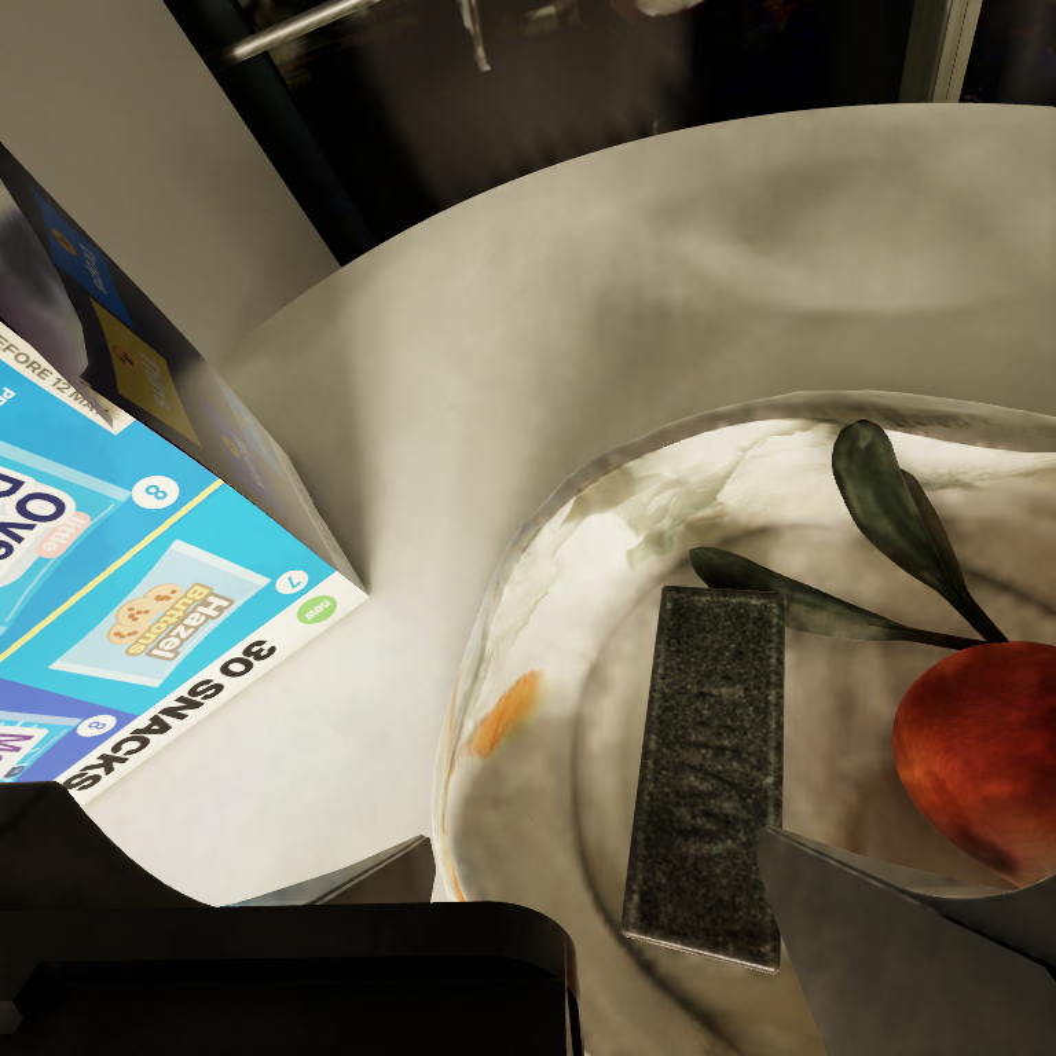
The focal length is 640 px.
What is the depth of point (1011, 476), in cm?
22.9
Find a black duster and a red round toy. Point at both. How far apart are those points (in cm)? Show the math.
Black duster: at (740, 699), depth ~ 23.1 cm
Red round toy: at (972, 706), depth ~ 19.1 cm
Offset in the image plane ~ 5.7 cm
Depth offset = 23.1 - 19.1 = 4.0 cm
Straight-line distance = sqrt(offset in the image plane**2 + depth offset**2) = sqrt(5.7**2 + 4.0**2) = 7.0 cm
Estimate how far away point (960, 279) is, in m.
0.350
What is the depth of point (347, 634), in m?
0.360
